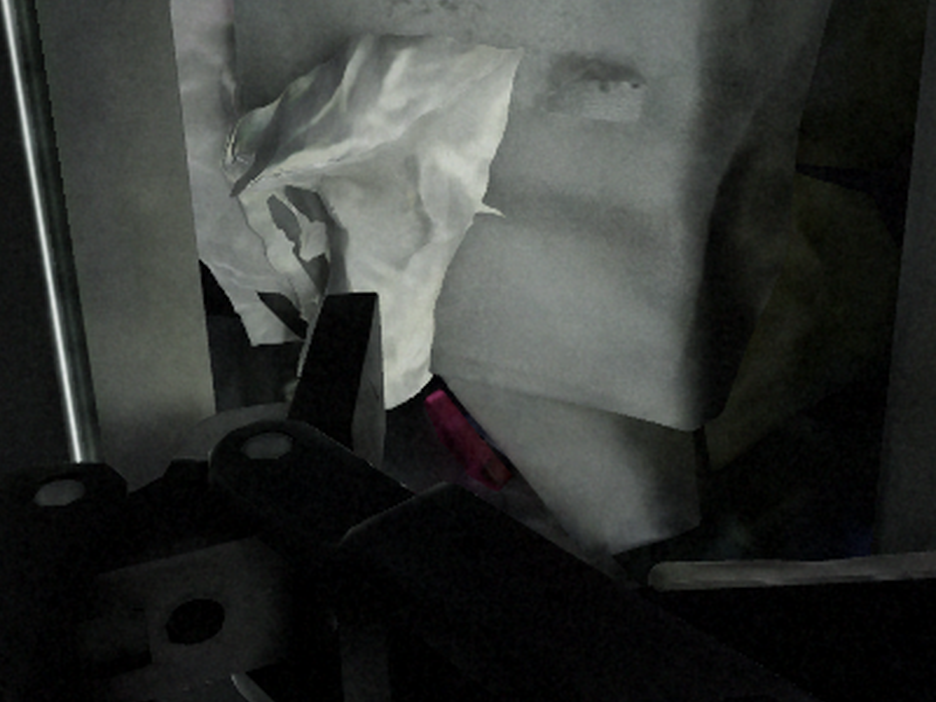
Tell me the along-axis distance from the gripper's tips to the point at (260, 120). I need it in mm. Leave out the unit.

160

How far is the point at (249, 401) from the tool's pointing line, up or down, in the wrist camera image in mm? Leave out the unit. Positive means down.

114

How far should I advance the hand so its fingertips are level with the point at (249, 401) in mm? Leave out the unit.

184

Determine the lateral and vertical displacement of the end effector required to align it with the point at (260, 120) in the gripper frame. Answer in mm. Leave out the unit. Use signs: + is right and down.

(-90, 11)

